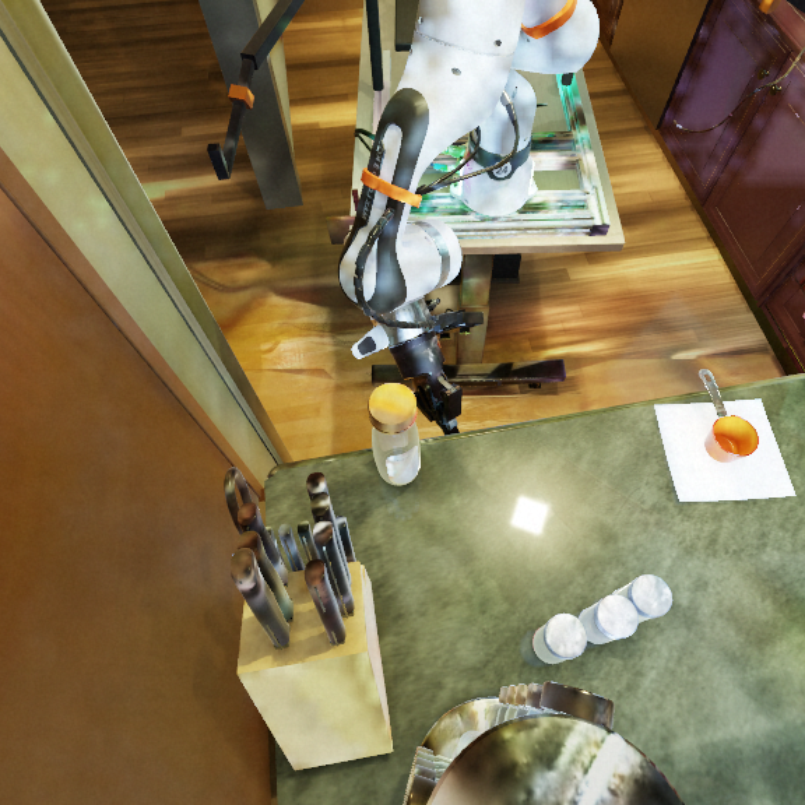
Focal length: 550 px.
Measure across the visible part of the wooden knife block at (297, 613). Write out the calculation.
Actual size ≈ 12.7 cm
Edge pixels: (241, 621), (372, 604)
Apparent size = sqrt((372 - 241)^2 + (621 - 604)^2) = 132 px
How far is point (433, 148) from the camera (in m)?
0.597
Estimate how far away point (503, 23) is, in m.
0.543
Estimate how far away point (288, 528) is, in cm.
48.9
